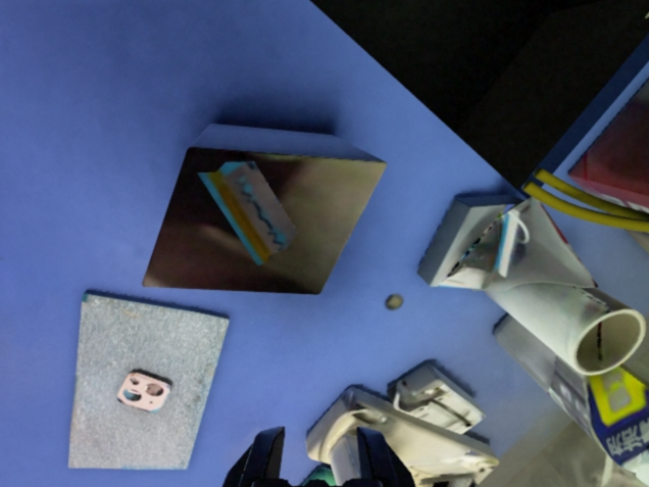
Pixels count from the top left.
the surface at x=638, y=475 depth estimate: 23 cm.
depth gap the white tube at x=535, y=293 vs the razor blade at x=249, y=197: 13 cm.
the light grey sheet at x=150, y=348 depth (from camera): 28 cm.
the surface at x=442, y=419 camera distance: 35 cm.
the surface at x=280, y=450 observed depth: 16 cm.
